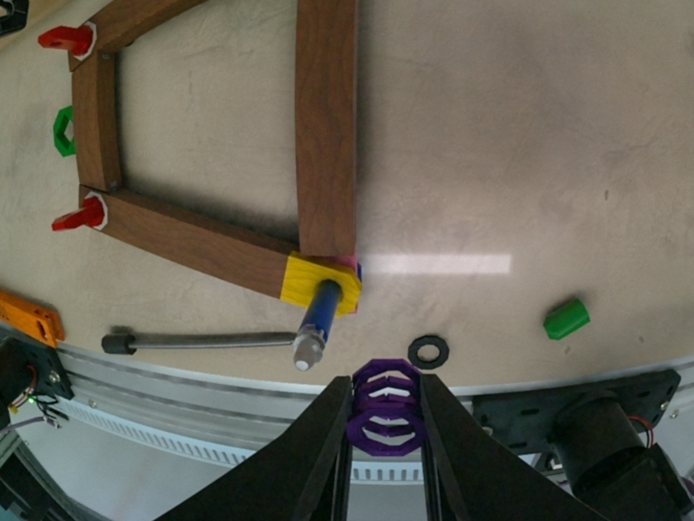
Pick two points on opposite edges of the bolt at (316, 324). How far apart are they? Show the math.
Physical size ≈ 1.2 cm
Opposite edges: (302, 320), (330, 329)
Apparent size = √((330 − 302)² + (329 − 320)²) = 29 px
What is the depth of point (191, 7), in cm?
13.3
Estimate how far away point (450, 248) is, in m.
0.189
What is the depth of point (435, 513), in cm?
6.4
